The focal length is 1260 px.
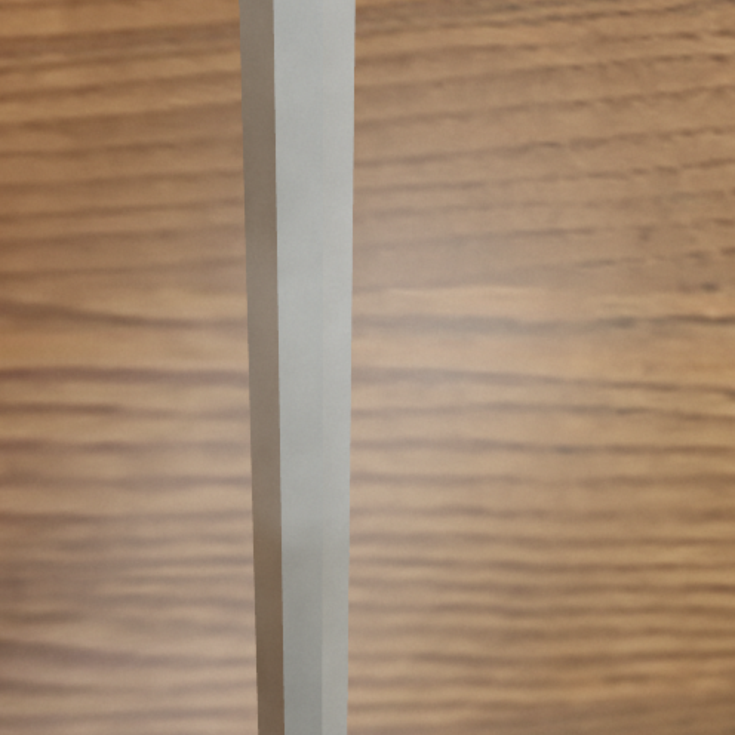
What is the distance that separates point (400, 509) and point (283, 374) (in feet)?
0.457

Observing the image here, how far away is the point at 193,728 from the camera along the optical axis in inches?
7.52

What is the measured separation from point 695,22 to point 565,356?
7.8 centimetres

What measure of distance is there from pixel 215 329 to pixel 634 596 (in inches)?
3.31

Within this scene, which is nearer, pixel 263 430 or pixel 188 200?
pixel 263 430

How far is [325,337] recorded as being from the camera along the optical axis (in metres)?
0.071

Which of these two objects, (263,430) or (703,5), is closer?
(263,430)

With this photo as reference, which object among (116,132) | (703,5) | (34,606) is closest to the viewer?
(34,606)

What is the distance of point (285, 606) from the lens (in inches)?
3.10

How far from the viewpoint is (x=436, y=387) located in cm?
21.7

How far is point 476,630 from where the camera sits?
20.7cm

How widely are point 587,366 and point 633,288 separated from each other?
0.019 meters

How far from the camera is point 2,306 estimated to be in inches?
7.90

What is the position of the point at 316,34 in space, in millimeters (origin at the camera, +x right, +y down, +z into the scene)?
(-3, -17, 64)

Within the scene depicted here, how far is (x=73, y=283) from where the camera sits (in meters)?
0.205

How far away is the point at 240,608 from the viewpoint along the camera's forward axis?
0.649ft

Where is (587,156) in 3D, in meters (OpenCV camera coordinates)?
(0.041, -0.039, 0.237)

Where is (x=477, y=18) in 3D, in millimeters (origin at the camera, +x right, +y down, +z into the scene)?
(21, -66, 239)

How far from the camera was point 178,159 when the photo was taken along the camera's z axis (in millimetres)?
215

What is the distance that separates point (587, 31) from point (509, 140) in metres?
0.030

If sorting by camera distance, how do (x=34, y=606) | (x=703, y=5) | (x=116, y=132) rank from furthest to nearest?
(x=703, y=5) → (x=116, y=132) → (x=34, y=606)

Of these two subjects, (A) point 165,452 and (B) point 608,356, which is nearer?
(A) point 165,452
